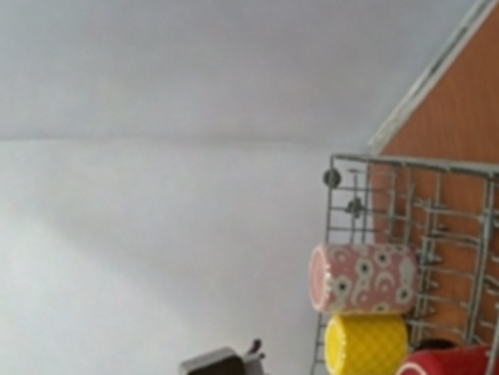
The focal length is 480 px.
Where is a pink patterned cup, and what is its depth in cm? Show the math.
Location: (342, 284)
Opposite edges: (364, 243), (364, 313)
Span in pixels = 313 - 243 = 70 px
Real span ≈ 8.2 cm
Depth = focal length * real span / span in pixels = 480 * 8.2 / 70 = 56.2 cm
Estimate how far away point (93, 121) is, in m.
0.768
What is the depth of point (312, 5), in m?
0.461
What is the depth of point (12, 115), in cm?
73.8
